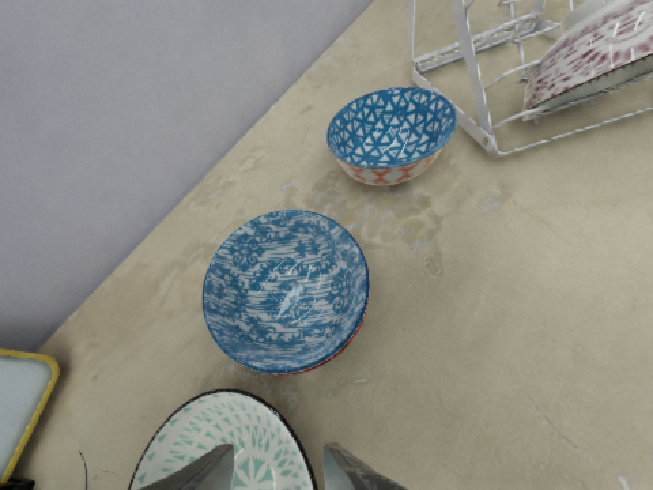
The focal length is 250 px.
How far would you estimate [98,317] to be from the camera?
26.4 centimetres

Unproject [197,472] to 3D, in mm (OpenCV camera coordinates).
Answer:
(-33, 57, 59)

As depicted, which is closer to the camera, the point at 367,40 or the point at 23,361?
the point at 23,361

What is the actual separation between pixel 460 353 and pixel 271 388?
0.15 m

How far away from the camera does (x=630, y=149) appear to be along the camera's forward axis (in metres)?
0.27

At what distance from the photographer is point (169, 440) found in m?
0.15

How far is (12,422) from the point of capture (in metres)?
0.19

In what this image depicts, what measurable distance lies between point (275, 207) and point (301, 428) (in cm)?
22.2

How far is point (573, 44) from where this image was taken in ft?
0.72

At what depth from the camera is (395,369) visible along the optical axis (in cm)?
20.3

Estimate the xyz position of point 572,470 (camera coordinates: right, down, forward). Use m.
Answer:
(0.134, 0.128, 0.169)

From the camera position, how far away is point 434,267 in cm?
24.0

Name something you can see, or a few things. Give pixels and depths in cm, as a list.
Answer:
- blue patterned bowl (295,319): 20.7 cm

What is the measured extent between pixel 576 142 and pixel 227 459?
0.37 meters

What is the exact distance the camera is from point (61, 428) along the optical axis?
8.18 inches

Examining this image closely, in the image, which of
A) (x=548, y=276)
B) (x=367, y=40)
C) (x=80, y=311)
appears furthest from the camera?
(x=367, y=40)

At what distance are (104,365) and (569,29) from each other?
0.52 meters

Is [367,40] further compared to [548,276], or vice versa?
[367,40]
